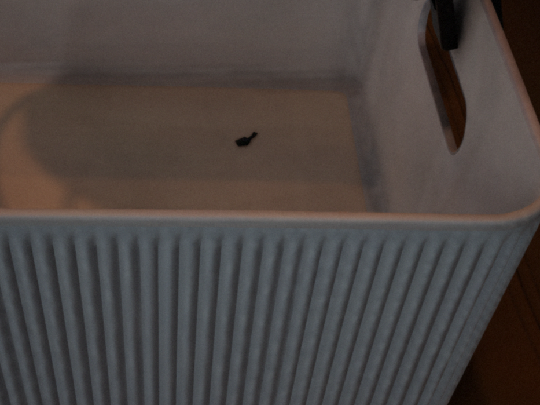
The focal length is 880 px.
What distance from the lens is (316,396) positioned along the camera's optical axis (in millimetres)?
328

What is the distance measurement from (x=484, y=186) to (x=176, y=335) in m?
0.128

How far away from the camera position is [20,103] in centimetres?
53.0

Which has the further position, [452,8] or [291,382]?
[452,8]

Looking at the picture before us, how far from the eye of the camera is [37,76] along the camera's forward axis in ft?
1.799

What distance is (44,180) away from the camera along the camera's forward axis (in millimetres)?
482

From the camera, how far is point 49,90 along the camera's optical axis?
0.542 metres

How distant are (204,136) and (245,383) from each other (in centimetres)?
22.3

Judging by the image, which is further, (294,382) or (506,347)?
(506,347)

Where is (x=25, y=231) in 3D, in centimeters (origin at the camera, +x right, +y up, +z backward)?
(-7.1, -0.8, -25.5)

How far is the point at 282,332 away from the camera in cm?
29.9

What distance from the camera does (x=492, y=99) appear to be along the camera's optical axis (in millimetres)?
330

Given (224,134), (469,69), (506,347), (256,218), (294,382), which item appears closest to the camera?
(256,218)

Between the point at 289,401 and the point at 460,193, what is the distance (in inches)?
4.29

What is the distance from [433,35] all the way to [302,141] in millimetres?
112

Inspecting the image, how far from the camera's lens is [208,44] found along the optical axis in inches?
21.40

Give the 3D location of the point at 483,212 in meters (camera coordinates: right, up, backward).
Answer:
(0.080, -0.004, -0.331)

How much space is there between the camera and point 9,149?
49.9 cm

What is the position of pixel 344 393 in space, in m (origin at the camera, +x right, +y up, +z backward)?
(0.028, -0.071, -0.330)

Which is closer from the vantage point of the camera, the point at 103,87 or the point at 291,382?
the point at 291,382

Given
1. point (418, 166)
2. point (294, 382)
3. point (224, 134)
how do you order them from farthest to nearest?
point (224, 134) → point (418, 166) → point (294, 382)

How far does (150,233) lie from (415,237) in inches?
3.12

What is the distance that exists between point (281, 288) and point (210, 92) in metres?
0.287
